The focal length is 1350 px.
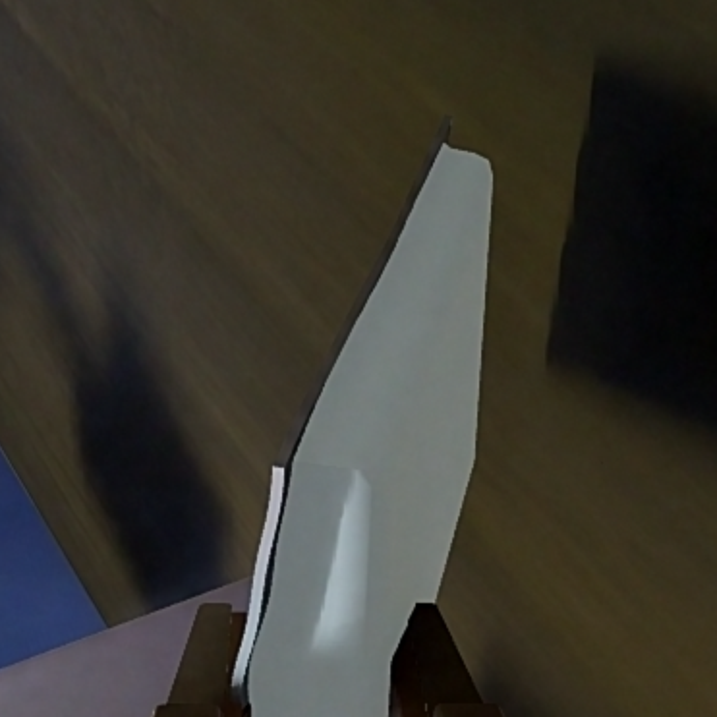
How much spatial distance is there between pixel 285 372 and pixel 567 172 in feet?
0.478

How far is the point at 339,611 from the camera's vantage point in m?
0.150

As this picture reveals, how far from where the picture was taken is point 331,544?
0.479 ft

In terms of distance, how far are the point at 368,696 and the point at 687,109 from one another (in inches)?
4.11

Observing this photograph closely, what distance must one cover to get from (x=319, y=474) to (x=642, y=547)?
0.411 ft

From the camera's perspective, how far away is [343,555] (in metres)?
0.147

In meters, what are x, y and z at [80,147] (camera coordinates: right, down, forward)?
(-0.095, -0.072, 0.459)

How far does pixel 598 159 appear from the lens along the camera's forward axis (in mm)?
230

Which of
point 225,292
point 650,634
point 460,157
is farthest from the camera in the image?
point 225,292

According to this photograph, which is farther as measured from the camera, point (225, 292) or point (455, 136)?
point (225, 292)

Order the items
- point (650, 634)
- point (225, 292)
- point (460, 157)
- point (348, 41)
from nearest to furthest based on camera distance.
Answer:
point (460, 157)
point (650, 634)
point (348, 41)
point (225, 292)

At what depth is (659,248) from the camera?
0.223 metres

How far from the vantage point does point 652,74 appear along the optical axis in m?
0.213

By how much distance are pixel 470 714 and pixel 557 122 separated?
0.124 m

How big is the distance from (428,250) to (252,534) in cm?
26.0

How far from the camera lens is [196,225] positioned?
1.282 ft

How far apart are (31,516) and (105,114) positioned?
34.5cm

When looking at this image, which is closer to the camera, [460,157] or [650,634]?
[460,157]

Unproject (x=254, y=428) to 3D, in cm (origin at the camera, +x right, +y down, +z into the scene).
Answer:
(-3.1, 2.1, 40.0)

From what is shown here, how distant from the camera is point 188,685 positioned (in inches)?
6.09

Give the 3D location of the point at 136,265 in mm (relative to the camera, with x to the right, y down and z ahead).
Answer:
(-74, -31, 446)

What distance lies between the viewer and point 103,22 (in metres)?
0.405
